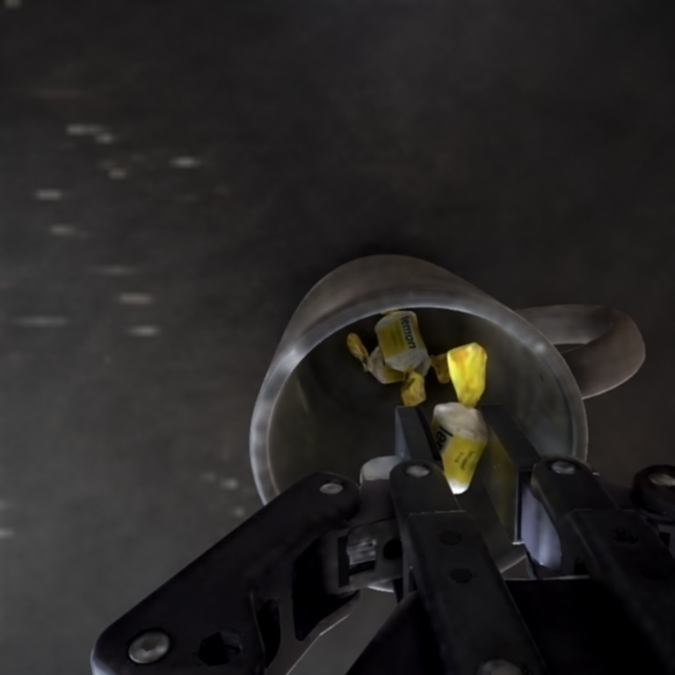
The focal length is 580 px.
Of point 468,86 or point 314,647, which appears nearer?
point 468,86

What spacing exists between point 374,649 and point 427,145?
199 millimetres

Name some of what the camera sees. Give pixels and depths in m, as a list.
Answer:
- sweet [461,448]: 0.155 m

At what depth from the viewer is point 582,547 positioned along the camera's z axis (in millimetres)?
94

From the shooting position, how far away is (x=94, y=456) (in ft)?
0.890

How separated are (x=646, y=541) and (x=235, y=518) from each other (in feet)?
0.731

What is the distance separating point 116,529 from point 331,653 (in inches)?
5.15

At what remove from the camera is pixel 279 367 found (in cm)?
14.8

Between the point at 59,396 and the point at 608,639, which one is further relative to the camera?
the point at 59,396

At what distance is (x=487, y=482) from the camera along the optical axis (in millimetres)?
159

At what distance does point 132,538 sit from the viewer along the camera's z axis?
0.285 metres

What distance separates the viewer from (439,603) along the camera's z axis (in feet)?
0.259

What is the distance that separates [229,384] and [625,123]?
19.9 cm

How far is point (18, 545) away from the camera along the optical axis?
28.4 centimetres

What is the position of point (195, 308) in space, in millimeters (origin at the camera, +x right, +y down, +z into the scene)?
(-62, -12, 252)

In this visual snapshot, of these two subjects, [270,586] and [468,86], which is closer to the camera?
[270,586]

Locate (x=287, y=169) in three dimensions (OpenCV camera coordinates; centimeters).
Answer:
(-2.0, -6.9, 23.6)

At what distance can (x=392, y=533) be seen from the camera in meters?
0.117
